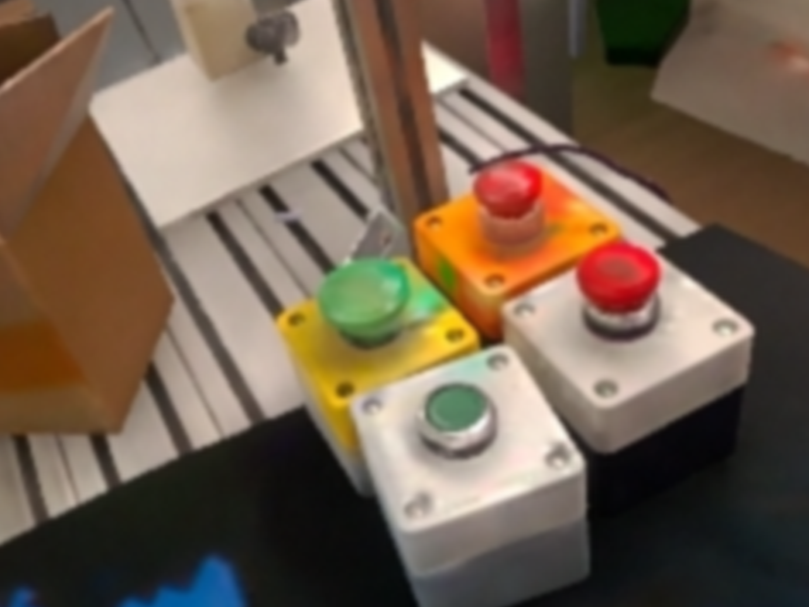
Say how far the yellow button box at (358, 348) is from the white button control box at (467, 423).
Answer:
Measured point to point, the yellow button box at (358, 348) and the white button control box at (467, 423) are 7.9 cm apart.
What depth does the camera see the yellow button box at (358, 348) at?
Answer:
The estimated depth of the yellow button box at (358, 348) from the camera is 39.9 cm.
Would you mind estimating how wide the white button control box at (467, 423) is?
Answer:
The width across the white button control box at (467, 423) works out to 7.6 cm.
